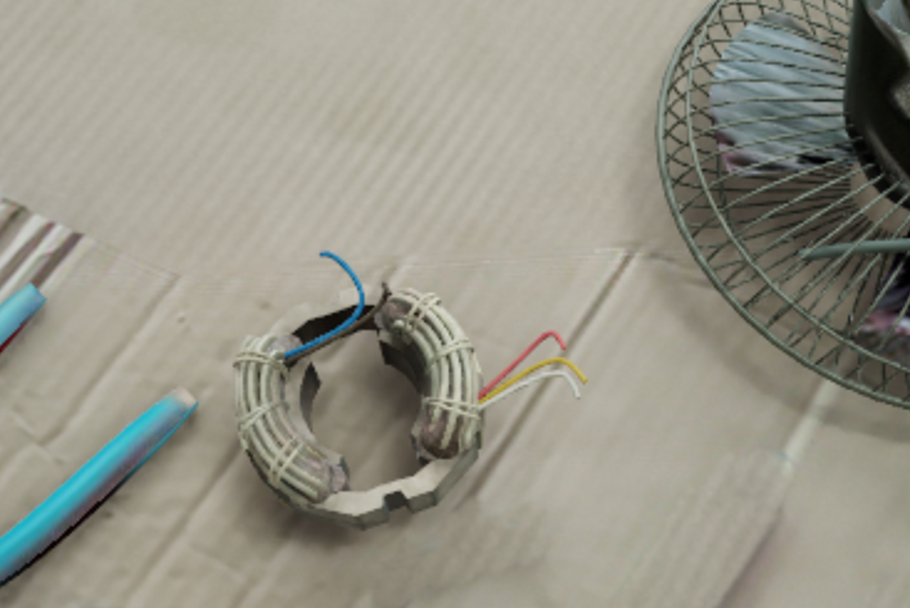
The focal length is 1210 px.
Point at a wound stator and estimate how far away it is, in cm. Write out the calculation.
Pixel: (447, 440)
Edges: (333, 303), (461, 476)
Apparent span = √((461 − 333)² + (476 − 303)²) = 215 px
Actual span ≈ 8.5 cm
Distance = focal length × actual span / apparent span = 1210 × 8.5 / 215 = 47.8 cm
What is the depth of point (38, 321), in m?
0.521
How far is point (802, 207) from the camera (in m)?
0.551
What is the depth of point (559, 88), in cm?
56.7
